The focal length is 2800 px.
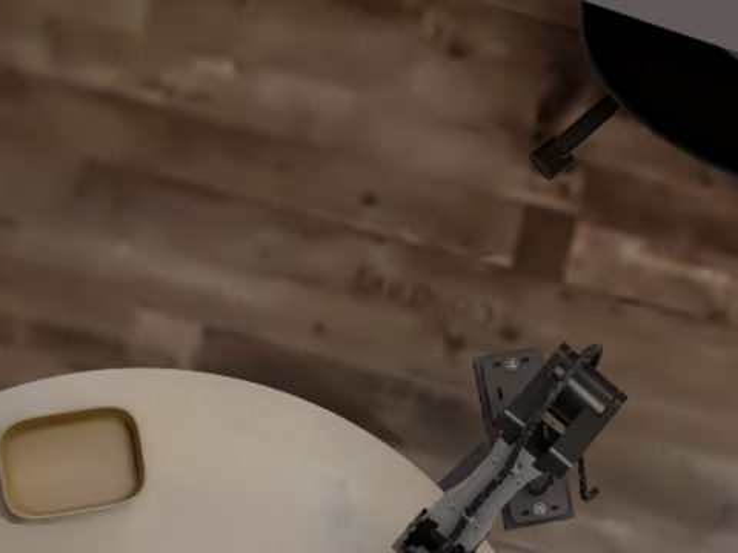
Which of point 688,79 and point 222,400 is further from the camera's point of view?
point 688,79

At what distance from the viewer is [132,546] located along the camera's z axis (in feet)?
10.75

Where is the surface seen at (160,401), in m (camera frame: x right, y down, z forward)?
(-0.247, 0.148, 3.312)

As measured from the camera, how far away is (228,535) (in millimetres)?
3290

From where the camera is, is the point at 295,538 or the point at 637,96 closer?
the point at 295,538

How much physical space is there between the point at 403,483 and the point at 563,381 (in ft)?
1.59

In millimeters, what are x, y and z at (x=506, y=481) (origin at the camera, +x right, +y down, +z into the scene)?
(146, 217, 2958)

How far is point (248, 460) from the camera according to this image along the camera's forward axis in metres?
3.31

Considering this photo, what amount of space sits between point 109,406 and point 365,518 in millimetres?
331

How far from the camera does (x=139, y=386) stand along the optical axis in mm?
3313

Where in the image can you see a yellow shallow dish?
(71, 443)

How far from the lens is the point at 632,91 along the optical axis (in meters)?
3.75

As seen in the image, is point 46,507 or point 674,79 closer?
point 46,507

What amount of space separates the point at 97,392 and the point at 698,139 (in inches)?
36.89

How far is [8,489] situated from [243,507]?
0.907ft

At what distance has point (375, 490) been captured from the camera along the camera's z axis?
3.32 meters

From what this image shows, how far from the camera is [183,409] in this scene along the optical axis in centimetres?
331.3

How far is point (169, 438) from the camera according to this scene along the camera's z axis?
330.5 cm
